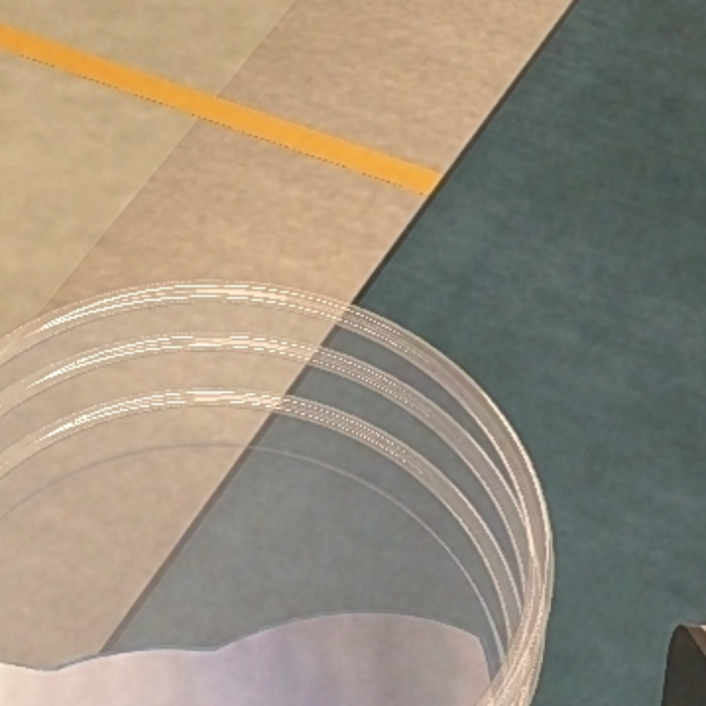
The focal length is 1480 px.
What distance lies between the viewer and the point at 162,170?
4.743 feet

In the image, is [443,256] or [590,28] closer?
[443,256]

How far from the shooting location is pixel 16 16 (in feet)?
5.227

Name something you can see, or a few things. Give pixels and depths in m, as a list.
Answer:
- clear plastic jar [111, 687]: 0.172 m

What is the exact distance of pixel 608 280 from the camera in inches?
11.76

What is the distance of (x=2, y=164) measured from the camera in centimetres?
143.4

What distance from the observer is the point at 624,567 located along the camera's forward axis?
0.252 metres

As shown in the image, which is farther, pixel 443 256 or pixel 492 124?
pixel 492 124

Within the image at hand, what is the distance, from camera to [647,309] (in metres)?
0.294

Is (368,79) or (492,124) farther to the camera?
(368,79)

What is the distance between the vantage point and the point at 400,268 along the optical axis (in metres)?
0.296

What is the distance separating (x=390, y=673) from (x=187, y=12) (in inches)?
60.02

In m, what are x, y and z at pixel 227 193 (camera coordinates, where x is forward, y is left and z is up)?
(1.430, 0.121, 0.153)

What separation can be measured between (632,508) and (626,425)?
19 mm

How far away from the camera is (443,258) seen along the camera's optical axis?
299 millimetres

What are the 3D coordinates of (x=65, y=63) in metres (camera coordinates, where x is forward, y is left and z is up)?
(1.544, 0.298, 0.300)

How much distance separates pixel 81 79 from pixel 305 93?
23.1 cm
